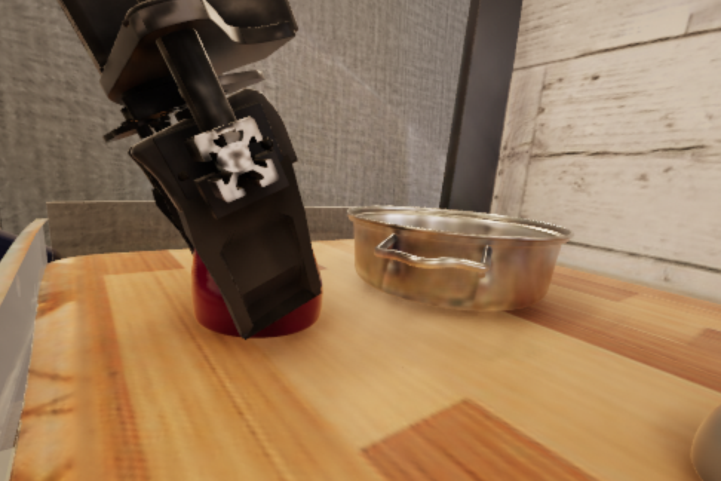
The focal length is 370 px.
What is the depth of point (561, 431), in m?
0.074
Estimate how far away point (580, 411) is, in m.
0.081
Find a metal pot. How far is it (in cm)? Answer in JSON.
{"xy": [463, 248], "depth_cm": 12.6}
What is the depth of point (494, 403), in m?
0.081
